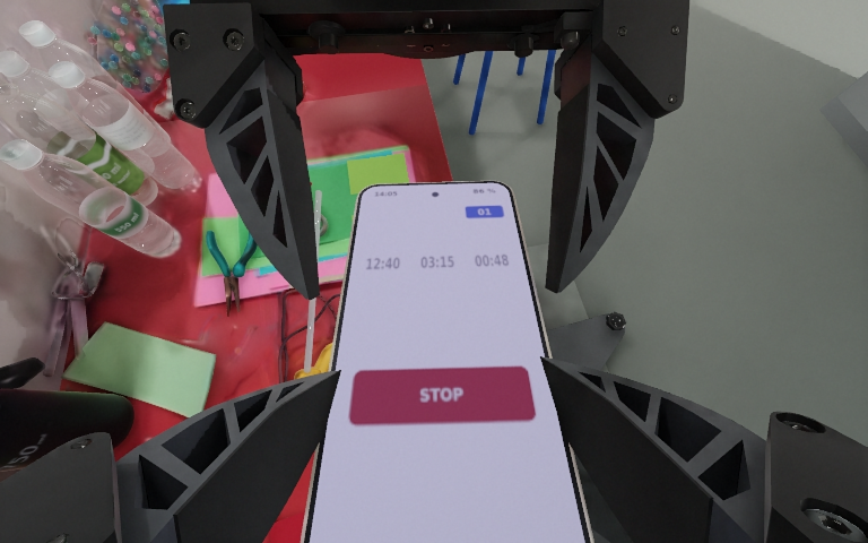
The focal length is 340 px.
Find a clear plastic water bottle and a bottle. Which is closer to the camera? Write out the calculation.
Clear plastic water bottle: at (79, 200), depth ≈ 43.8 cm
Bottle: at (130, 135), depth ≈ 50.8 cm
Comparison: 43.8 < 50.8
Answer: clear plastic water bottle
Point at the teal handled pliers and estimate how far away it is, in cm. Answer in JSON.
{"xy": [231, 286], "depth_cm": 54.0}
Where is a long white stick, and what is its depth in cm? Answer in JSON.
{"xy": [306, 367], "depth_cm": 41.3}
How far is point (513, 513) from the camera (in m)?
0.094
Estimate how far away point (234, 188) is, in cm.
11.0
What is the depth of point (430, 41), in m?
0.117
